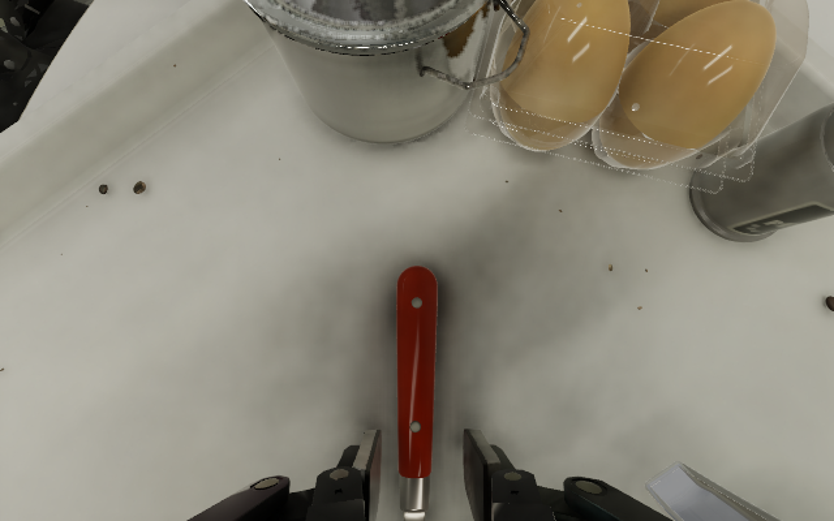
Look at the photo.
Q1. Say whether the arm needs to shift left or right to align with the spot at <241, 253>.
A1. left

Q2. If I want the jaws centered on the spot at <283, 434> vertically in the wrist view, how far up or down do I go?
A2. 0.4 cm up

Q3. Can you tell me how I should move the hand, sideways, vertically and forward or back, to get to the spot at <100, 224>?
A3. 15.5 cm left, 9.9 cm up, 1.1 cm forward

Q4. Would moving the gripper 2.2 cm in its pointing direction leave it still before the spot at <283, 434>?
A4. no

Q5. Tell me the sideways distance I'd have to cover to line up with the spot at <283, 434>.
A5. 6.1 cm left

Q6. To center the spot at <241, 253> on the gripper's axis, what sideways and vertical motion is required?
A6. 8.6 cm left, 8.5 cm up

